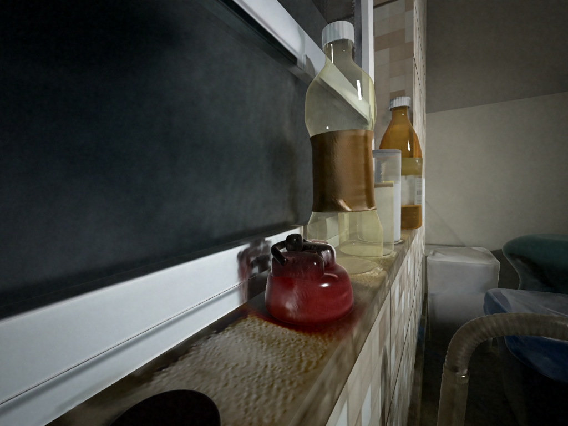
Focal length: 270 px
distance from camera to the flexible gooseneck tap at pixel column 458, row 364?
18.8 centimetres
Relative to the camera, is the clear yellowish bottle at pixel column 344, row 127 nearer than the small red container at pixel column 305, row 279? Return a boolean.
False
How far is the surface at column 451, row 376 from me, looking through this camera?
19.1 centimetres
Which one is less deep in the scene, the surface at column 458, row 381 or the surface at column 491, row 255?
The surface at column 458, row 381
Which one is less deep in the scene, the surface at column 266, row 296 or the surface at column 331, row 168?
The surface at column 266, row 296
How far off is the surface at column 313, row 249 from whoever took this picture?
17.4 centimetres
How far are the small red container at pixel column 305, row 279 and the flexible gooseneck tap at pixel column 458, row 364 from each other?
13.6 centimetres
What is the depth value of the surface at column 369, row 146?
23.3 centimetres
